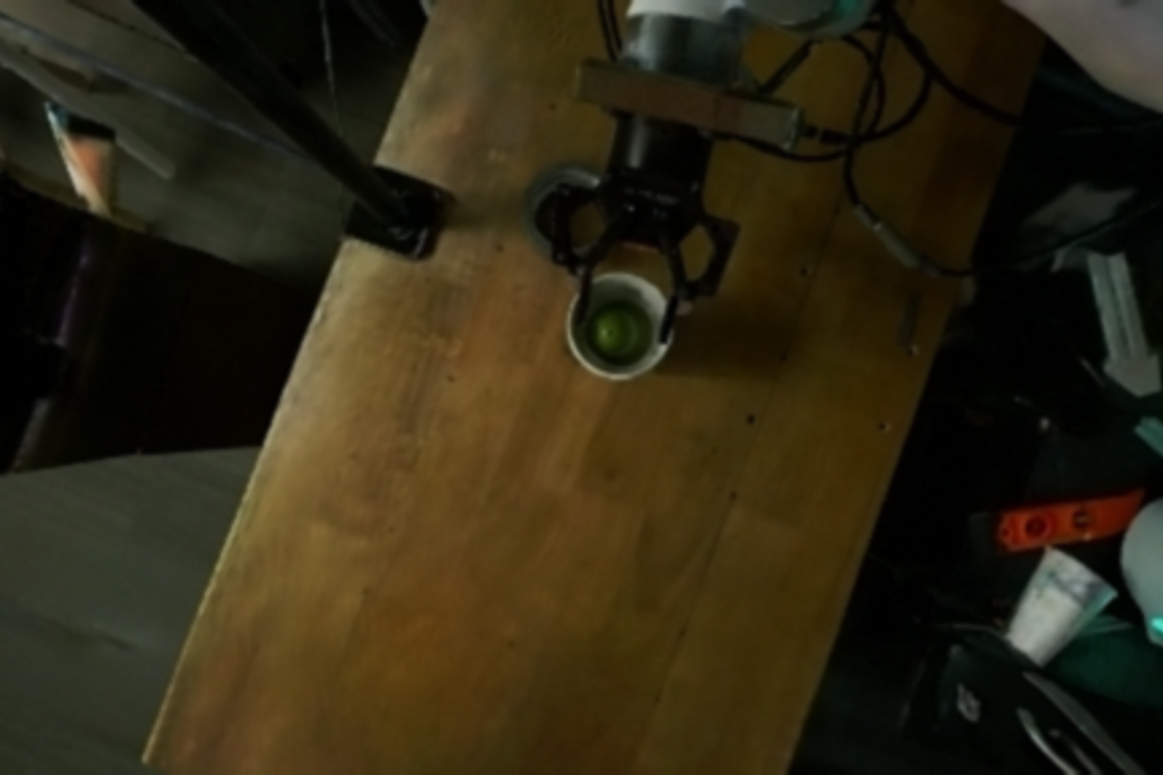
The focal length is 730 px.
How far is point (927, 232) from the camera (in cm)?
74.2
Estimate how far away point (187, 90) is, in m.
1.603
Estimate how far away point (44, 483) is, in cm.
156.9
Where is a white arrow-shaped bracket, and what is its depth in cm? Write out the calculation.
Pixel: (1105, 283)
Edges: (1104, 258), (1138, 394)
Apparent size = √((1138 - 1104)² + (394 - 258)²) = 140 px
Real size ≈ 15.9 cm
Distance from the camera = focal length × real size / apparent size = 730 × 15.9 / 140 = 82.9 cm
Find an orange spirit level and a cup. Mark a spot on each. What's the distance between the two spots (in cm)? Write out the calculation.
Orange spirit level: at (1064, 520), depth ≈ 79.6 cm
Cup: at (1056, 598), depth ≈ 75.0 cm
Gap across the image ≈ 8.0 cm
Depth gap = 79.6 - 75.0 = 4.6 cm
Total distance = √(gap across the image² + depth gap²) = √(8.0² + 4.6²) = 9.2 cm
